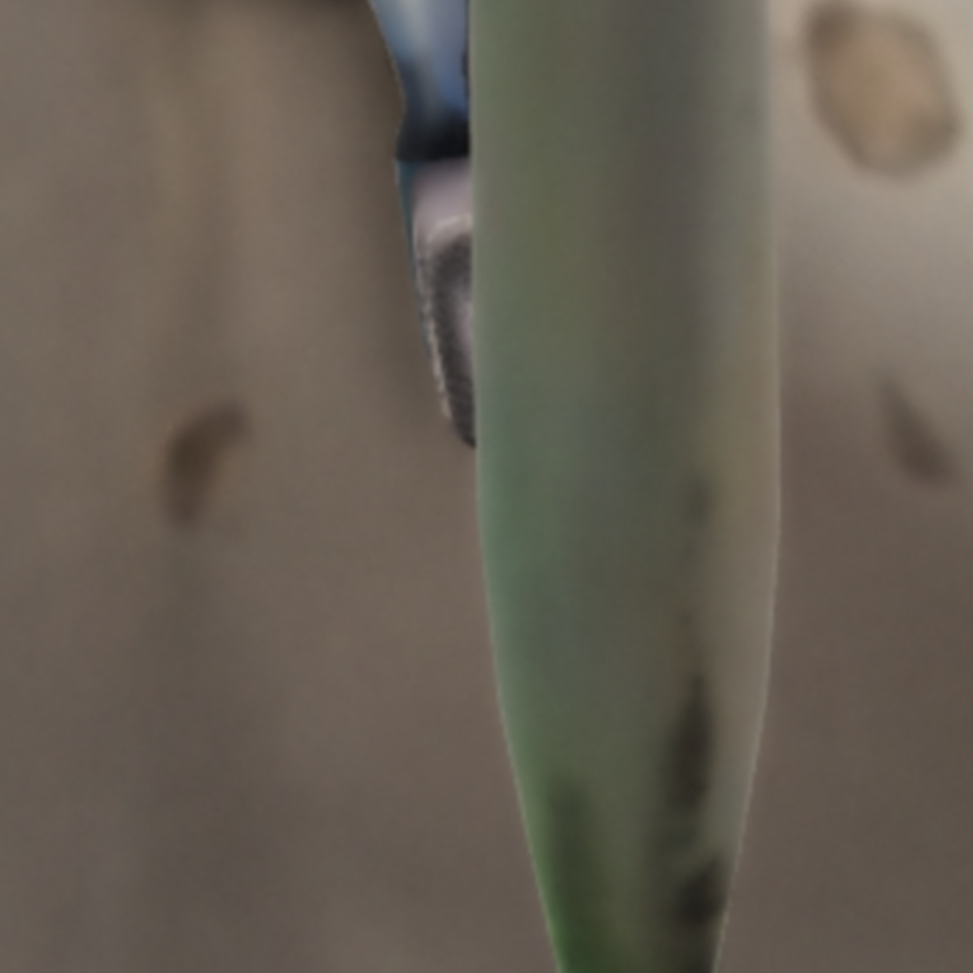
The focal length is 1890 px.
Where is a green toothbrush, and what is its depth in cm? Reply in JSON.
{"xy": [586, 117], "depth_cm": 7.3}
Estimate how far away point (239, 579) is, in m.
0.233
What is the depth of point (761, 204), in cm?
7.6
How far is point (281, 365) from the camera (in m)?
0.227
